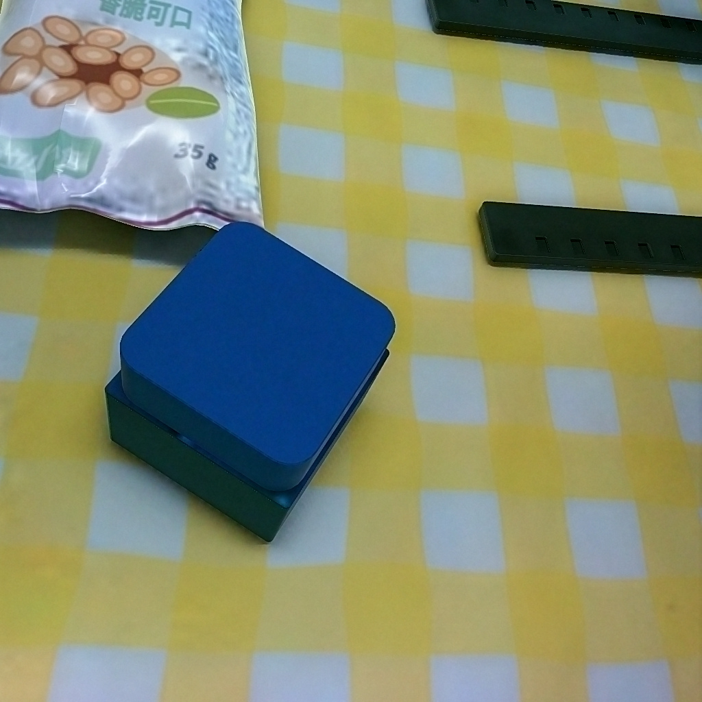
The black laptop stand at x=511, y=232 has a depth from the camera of 0.32 m.
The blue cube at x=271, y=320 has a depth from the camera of 0.21 m.
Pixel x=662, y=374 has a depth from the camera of 0.31 m.
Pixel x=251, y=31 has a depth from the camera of 0.35 m.
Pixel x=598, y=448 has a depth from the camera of 0.29 m.
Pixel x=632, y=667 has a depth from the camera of 0.25 m.
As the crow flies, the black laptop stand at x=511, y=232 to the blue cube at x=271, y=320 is 0.15 m.
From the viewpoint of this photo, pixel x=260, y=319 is 0.21 m away.
